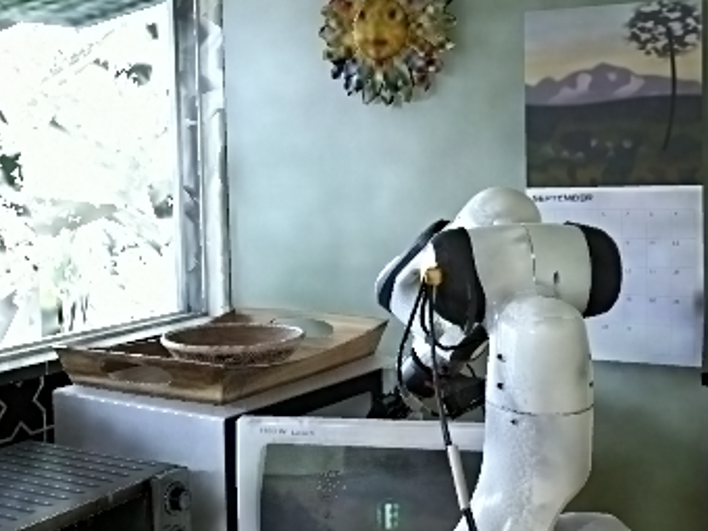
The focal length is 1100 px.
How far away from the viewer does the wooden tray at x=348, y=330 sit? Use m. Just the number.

2.07

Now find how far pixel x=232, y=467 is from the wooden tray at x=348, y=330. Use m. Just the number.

0.52

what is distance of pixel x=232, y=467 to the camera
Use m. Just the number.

1.60

